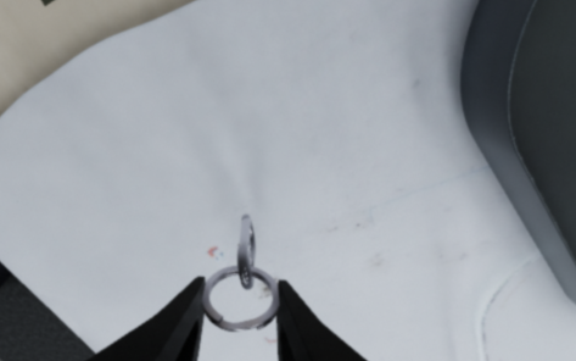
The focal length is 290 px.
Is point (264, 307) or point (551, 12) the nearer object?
point (551, 12)

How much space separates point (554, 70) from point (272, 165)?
0.453 ft

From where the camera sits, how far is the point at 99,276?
0.187 m

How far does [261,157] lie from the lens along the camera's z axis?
0.161m

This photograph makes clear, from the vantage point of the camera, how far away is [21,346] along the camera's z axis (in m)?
0.482

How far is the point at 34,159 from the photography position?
147mm

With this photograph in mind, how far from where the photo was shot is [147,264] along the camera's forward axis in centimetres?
18.6

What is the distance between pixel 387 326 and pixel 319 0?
222 millimetres

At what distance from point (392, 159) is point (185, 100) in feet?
0.381

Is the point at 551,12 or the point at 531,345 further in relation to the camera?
the point at 531,345

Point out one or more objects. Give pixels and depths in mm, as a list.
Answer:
- silver keychain hardware (264, 317): 97 mm

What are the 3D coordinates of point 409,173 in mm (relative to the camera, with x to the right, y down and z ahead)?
(66, -4, 174)

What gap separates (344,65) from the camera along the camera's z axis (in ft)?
0.475

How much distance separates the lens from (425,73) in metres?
0.151

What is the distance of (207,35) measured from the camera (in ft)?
0.433

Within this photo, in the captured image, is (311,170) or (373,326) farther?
(373,326)

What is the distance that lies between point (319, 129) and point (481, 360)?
0.792ft

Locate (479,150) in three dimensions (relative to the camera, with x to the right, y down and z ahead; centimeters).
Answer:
(10.0, -1.6, 17.2)
